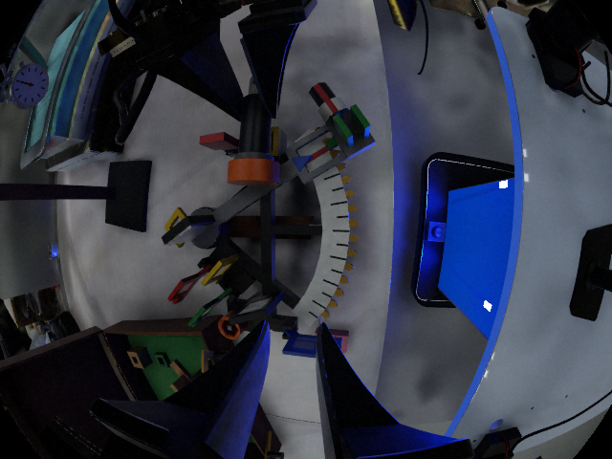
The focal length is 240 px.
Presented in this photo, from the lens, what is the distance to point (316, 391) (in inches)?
8.63

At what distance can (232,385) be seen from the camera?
6.4 centimetres

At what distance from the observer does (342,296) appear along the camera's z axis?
0.675ft

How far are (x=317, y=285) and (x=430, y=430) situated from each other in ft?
4.992

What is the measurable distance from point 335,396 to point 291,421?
0.251 m

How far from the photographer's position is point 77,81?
0.564ft

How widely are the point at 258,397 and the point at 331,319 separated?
0.135 metres

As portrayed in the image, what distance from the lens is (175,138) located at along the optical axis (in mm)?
229

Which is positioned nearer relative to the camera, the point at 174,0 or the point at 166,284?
the point at 174,0

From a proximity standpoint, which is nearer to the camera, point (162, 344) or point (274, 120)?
point (274, 120)

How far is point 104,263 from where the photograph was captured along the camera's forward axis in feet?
0.898

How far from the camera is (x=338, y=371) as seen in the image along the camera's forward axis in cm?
7.1

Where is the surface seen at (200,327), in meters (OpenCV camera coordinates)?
(-0.099, 0.092, 0.201)

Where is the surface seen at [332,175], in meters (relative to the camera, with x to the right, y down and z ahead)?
(0.018, -0.036, 0.160)

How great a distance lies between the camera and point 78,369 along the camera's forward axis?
0.204 meters

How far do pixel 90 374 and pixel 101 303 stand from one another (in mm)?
122

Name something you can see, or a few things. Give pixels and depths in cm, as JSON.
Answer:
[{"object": "cap", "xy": [265, 171], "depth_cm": 13.5}, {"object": "arc-shaped instrument", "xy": [237, 270], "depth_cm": 17.9}, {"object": "blue book", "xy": [58, 127], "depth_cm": 16.5}]

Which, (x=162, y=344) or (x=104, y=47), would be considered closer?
(x=104, y=47)
